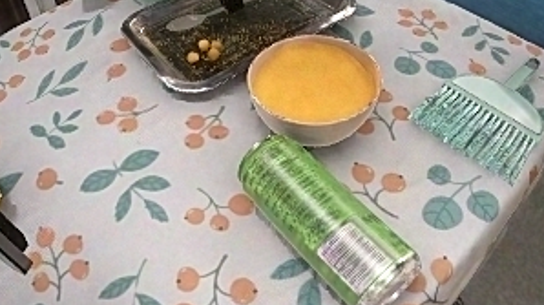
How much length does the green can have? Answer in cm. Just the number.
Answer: 15.2
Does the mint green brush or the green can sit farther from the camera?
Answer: mint green brush
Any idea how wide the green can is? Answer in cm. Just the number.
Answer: 5.5
